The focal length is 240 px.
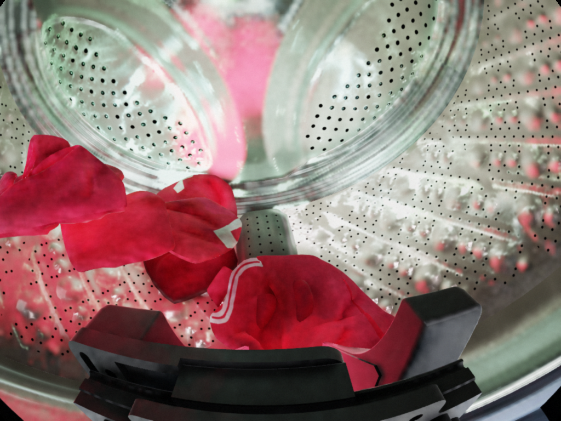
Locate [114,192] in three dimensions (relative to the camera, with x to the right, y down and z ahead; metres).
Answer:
(-0.073, -0.008, 0.088)

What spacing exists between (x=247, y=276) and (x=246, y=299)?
0.020 m

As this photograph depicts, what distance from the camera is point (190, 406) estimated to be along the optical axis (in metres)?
0.028

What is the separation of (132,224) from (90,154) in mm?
46

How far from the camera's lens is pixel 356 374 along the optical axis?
0.242 feet

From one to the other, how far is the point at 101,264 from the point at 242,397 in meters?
0.101

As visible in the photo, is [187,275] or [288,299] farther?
[187,275]

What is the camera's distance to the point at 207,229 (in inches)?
7.05

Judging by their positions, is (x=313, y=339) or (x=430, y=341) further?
(x=313, y=339)

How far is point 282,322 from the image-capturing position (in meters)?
0.172

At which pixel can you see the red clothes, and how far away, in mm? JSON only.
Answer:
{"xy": [193, 215], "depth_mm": 197}

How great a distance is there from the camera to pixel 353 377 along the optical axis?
76 millimetres

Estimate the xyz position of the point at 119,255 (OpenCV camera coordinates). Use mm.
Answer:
(-79, 22, 98)

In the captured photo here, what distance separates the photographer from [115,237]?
104 millimetres

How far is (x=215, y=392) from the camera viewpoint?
0.096 feet

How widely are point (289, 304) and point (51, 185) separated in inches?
6.97

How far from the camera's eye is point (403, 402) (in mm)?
23

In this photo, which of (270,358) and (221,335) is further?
(221,335)
